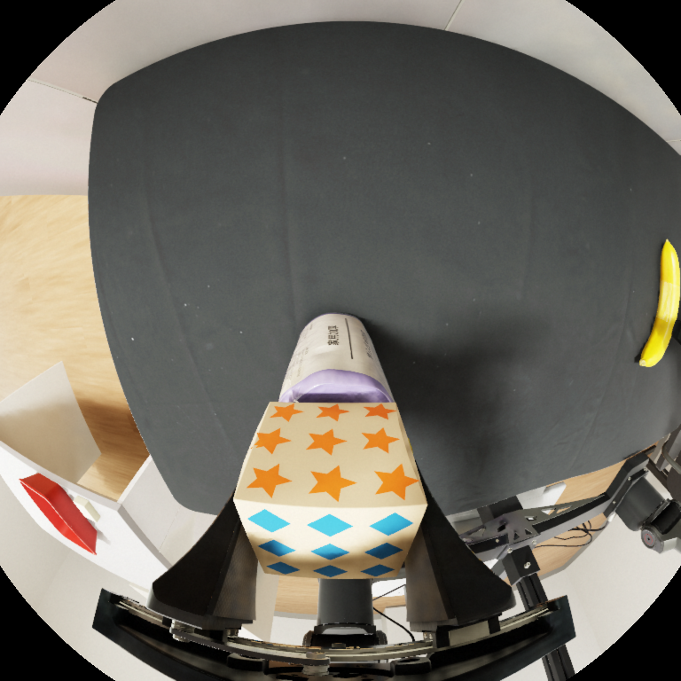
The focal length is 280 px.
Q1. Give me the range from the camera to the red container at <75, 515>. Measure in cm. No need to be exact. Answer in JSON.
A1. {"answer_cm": 40}

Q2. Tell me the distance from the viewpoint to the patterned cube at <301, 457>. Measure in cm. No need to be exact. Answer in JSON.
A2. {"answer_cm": 9}

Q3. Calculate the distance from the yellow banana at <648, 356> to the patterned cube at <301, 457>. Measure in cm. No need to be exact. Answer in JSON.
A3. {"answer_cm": 46}

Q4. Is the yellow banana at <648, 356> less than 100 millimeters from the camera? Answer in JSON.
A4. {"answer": false}

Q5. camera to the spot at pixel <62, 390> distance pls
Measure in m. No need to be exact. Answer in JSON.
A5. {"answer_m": 1.08}

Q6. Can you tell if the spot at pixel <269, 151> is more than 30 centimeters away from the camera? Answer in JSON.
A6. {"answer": false}

